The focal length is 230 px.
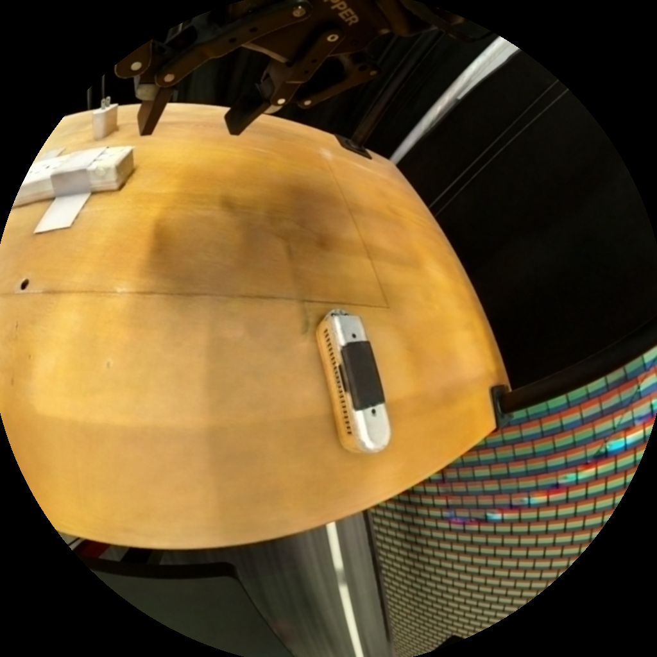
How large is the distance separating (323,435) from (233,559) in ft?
2.943

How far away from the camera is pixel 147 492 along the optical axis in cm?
6.8

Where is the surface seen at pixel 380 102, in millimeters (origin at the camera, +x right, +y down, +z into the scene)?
(98, -428, 289)

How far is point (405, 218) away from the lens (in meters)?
0.311

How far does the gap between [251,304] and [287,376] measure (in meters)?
0.050

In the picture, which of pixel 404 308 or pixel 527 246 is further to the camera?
pixel 527 246

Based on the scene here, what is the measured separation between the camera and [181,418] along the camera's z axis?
0.094m

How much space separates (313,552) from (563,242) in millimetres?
1151

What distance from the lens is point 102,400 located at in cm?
7.5

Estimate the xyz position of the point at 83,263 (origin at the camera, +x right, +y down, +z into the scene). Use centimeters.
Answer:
(-16.4, -4.4, 9.0)

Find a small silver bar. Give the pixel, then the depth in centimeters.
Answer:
(353, 367), 12.2 centimeters

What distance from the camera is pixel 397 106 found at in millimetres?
378

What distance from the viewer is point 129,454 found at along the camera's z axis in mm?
72

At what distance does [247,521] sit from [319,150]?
450 mm

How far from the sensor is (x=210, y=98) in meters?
0.253

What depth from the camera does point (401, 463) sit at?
136 mm

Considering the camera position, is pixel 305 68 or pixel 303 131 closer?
pixel 305 68

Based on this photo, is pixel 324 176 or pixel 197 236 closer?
pixel 197 236
